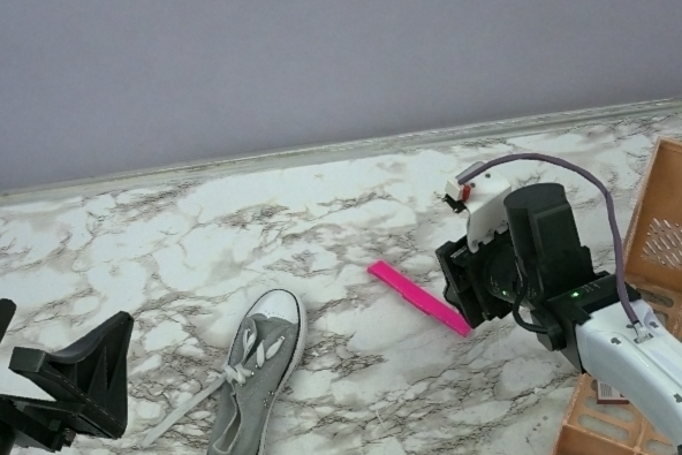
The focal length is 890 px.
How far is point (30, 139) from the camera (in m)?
1.229
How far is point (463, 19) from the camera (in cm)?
112.7
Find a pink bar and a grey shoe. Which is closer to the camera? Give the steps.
Pink bar: at (401, 287), depth ≈ 114.4 cm
Grey shoe: at (244, 412), depth ≈ 102.7 cm
Comparison: 102.7 < 114.4
Answer: grey shoe
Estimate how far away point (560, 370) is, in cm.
108.8
